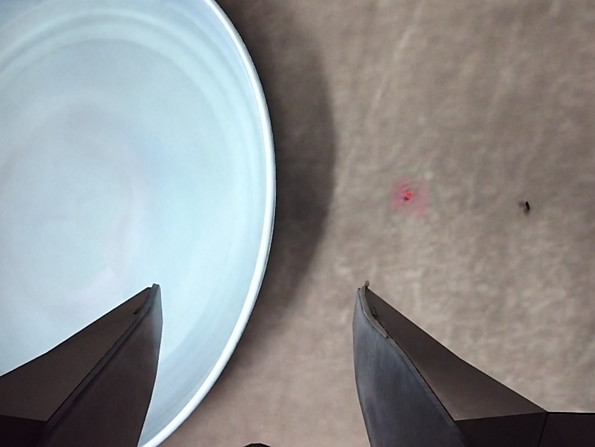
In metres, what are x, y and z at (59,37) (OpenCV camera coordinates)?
(-0.098, -0.077, 0.258)

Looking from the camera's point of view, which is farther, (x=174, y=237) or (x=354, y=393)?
(x=174, y=237)

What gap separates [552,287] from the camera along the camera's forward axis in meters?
0.177

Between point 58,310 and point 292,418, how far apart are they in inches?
4.09

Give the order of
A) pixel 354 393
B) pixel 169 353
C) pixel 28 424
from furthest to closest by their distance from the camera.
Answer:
pixel 169 353
pixel 354 393
pixel 28 424

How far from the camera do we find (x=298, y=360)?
20.6cm

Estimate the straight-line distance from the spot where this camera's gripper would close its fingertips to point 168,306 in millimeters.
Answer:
96

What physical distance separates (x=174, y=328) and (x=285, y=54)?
0.348 ft

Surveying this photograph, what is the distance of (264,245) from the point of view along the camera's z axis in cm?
18.3

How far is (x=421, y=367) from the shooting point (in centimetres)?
9.5

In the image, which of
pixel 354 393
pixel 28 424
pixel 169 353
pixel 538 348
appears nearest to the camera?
pixel 28 424

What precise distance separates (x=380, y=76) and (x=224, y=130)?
0.194 ft

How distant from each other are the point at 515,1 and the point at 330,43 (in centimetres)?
6.2

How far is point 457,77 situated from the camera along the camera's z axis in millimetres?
195

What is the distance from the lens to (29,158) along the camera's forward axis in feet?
0.846

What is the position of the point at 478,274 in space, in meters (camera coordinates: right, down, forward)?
(0.055, 0.015, 0.185)

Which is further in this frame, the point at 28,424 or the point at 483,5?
the point at 483,5

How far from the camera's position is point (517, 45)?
18.8 cm

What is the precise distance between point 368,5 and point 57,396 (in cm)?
17.0

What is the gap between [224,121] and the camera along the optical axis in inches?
8.73

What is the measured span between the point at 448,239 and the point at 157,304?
0.330ft

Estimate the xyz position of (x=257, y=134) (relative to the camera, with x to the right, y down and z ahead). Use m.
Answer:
(-0.014, -0.030, 0.209)

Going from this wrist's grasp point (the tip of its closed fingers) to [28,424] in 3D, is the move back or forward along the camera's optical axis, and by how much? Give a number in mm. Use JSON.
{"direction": "back", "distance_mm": 63}

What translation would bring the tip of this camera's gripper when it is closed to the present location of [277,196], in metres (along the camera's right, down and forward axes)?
(0.002, -0.028, 0.080)

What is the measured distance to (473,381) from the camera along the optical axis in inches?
3.59

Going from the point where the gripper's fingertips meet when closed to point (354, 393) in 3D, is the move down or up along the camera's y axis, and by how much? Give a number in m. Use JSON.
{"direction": "down", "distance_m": 0.036}

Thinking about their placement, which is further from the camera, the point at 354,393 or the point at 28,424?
the point at 354,393
